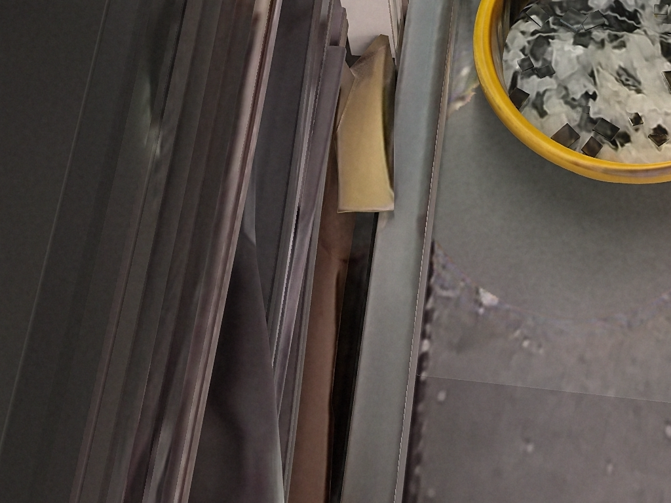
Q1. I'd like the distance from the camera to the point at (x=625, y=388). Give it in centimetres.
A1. 74.2 cm

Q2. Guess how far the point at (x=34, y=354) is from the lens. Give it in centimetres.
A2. 34.1 cm

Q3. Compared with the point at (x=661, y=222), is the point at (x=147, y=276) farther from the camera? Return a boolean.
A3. false

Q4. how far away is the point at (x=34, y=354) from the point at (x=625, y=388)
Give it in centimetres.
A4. 52.3 cm

